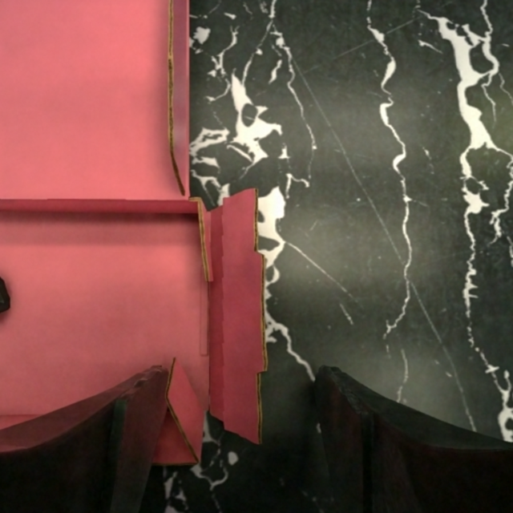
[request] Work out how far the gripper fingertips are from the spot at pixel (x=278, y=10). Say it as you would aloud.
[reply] one hundred forty-nine millimetres
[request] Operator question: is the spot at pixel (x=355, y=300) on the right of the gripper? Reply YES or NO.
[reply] YES
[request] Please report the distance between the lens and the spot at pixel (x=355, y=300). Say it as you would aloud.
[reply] one hundred forty-eight millimetres
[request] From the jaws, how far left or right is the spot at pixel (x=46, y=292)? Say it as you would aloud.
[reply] left seventy-seven millimetres
